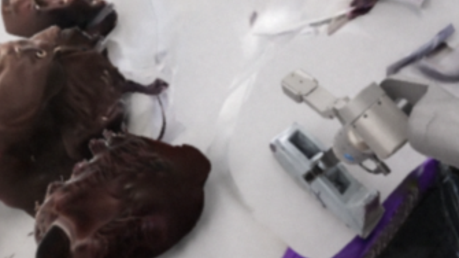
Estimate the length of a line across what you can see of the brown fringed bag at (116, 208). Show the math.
Physical size ≈ 26.3 cm
Endpoints: (46, 195), (196, 223)
Size in the image = √((196 - 46)² + (223 - 195)²) = 153 px
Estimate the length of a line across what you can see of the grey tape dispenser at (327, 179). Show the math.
Physical size ≈ 23.8 cm
Endpoints: (277, 135), (377, 223)
Size in the image = √((377 - 277)² + (223 - 135)²) = 133 px
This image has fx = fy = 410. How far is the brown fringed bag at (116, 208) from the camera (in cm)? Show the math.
Depth = focal length × physical size / size in the image = 410 × 26.3 / 153 = 70.5 cm
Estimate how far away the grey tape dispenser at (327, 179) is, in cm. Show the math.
Depth = focal length × physical size / size in the image = 410 × 23.8 / 133 = 73.4 cm
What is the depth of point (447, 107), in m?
0.40
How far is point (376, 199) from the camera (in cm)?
69.4
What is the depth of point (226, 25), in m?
1.11
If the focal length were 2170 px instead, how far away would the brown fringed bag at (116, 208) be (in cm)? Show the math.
Depth = focal length × physical size / size in the image = 2170 × 26.3 / 153 = 373.0 cm
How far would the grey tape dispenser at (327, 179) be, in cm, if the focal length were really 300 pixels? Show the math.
Depth = focal length × physical size / size in the image = 300 × 23.8 / 133 = 53.7 cm
